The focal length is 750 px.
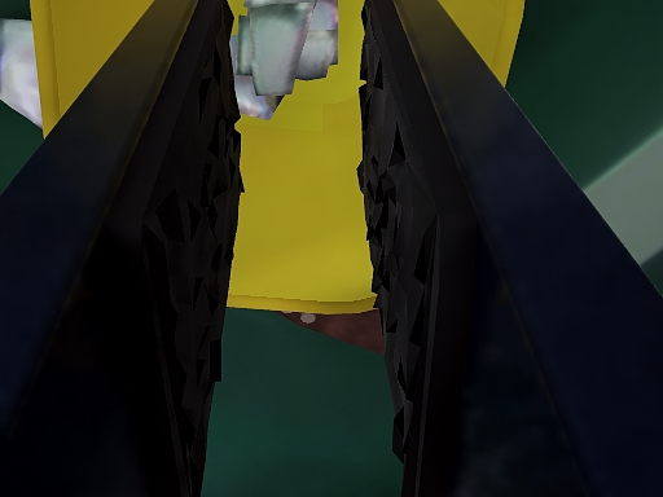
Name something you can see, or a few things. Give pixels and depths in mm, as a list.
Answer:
- scrap [277, 55]: 126 mm

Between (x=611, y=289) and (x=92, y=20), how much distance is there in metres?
0.081

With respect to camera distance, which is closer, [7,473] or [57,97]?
[7,473]

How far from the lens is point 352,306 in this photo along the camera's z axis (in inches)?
4.10

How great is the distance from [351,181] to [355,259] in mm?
21

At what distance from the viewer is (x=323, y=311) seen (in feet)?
0.342

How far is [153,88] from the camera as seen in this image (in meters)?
0.053

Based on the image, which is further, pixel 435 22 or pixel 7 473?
pixel 435 22

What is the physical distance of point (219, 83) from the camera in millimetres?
70

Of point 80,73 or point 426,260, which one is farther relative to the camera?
point 80,73

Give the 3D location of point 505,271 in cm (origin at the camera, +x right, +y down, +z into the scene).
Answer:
(0.8, 0.1, 3.4)

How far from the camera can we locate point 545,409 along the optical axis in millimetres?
28

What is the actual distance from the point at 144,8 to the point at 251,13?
0.017 m

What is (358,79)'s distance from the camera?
0.141 meters

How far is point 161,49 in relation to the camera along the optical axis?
0.060m

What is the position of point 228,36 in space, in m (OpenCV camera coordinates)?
(-0.011, -0.023, 0.081)

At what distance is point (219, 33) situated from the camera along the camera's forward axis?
0.236ft

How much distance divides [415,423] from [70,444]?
0.023 metres
